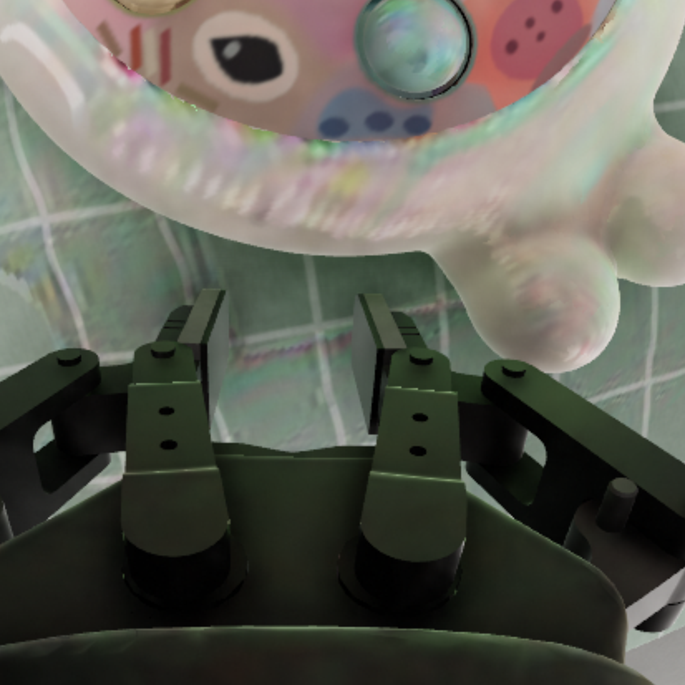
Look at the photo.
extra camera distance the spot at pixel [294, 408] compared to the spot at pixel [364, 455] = 9.6 cm
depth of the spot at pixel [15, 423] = 8.7 cm
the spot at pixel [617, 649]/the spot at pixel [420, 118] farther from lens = the spot at pixel [420, 118]
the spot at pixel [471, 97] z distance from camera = 10.6 cm
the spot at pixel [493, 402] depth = 11.3 cm
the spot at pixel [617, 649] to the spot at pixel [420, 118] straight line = 9.5 cm
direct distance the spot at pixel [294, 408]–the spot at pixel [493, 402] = 8.8 cm
